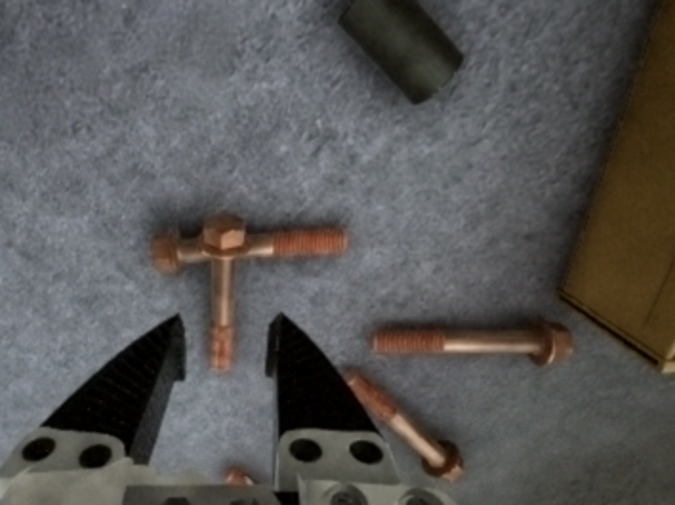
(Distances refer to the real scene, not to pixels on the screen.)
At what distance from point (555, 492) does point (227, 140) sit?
24.8 centimetres

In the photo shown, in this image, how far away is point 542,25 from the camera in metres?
0.156

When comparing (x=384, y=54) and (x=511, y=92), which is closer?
(x=384, y=54)

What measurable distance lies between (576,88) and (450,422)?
0.476ft

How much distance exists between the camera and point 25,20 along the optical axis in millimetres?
120

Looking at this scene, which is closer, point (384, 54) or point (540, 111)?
point (384, 54)

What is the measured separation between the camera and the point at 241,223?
0.437 feet

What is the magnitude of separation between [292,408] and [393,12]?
111 mm

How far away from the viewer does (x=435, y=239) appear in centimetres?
17.3

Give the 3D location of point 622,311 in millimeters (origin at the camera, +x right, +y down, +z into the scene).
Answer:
(87, 23, 158)

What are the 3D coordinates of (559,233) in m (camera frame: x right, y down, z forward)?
(0.077, -0.003, 0.181)

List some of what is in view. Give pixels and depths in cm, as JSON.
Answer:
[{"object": "copper bolt", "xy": [216, 242], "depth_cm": 12.9}, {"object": "dark sleeve", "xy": [374, 12], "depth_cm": 12.7}]

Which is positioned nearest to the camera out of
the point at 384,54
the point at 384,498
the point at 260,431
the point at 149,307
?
the point at 384,498

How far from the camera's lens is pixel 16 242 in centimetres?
13.8

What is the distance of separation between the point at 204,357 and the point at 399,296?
0.091 m

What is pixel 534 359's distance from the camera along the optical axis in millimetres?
185

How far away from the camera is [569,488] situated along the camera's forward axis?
0.234 meters

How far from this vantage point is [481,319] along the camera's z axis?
0.620 feet
